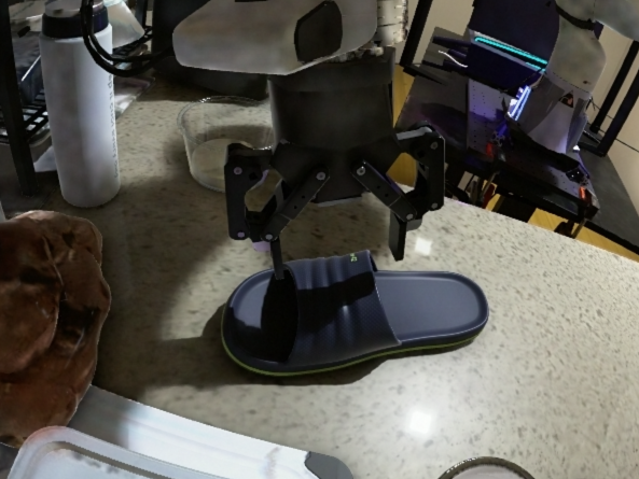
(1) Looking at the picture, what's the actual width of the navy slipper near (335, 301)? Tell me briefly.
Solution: The navy slipper near (335, 301): about 3.7in.
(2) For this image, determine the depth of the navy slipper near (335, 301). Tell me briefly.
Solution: I'd say 12.9in.
